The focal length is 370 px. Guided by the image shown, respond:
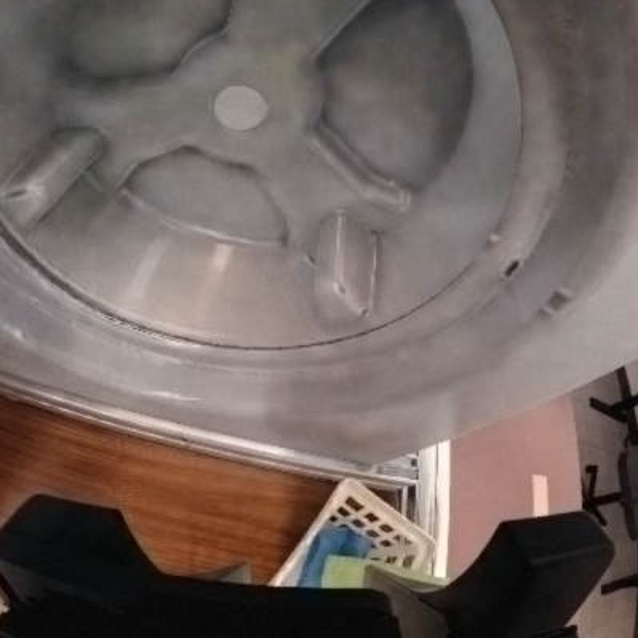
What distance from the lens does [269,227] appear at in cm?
24.9

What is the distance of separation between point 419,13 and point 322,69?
0.055 meters

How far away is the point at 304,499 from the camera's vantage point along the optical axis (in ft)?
0.926

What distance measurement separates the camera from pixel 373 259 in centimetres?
21.1

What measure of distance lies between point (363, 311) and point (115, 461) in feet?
0.725

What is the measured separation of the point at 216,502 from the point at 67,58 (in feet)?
1.062

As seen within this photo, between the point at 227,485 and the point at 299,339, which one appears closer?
the point at 299,339

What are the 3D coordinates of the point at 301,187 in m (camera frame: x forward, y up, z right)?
(0.199, 0.074, -0.010)

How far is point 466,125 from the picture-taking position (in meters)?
0.161

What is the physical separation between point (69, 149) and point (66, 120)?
28 millimetres

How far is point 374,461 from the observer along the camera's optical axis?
269mm

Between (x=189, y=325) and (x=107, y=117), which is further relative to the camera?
(x=189, y=325)

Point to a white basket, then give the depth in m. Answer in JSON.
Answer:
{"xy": [402, 523], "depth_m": 0.245}

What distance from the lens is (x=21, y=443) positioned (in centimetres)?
21.6

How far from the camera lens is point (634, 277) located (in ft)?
0.260

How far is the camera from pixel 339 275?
189 mm

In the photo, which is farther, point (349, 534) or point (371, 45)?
point (349, 534)

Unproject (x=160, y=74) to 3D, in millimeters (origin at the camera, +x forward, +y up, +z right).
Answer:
(153, 133, -81)
